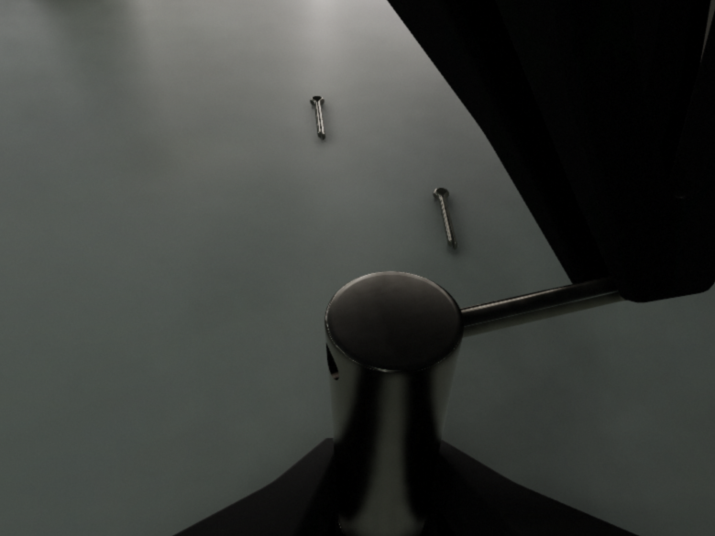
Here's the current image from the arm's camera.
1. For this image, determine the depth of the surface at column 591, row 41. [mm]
58 millimeters
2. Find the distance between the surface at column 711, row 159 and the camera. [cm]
6.7 centimeters
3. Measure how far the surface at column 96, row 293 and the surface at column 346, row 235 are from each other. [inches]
3.5 inches
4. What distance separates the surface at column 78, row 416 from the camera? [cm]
12.6 centimeters
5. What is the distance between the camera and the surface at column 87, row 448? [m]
0.119 meters
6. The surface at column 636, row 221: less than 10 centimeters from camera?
yes
